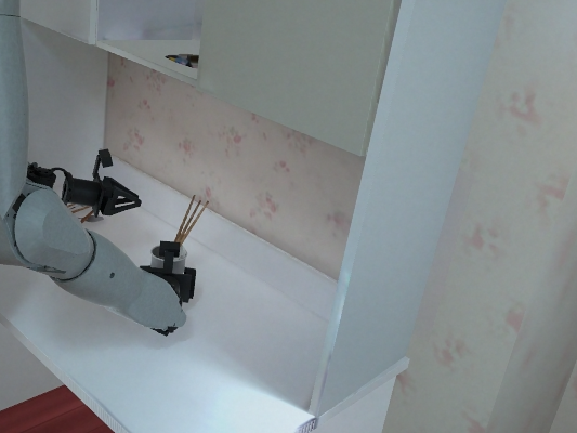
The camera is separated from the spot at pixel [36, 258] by 0.94 m.
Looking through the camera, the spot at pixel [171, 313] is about 1.28 m away.
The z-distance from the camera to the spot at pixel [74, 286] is 1.06 m.
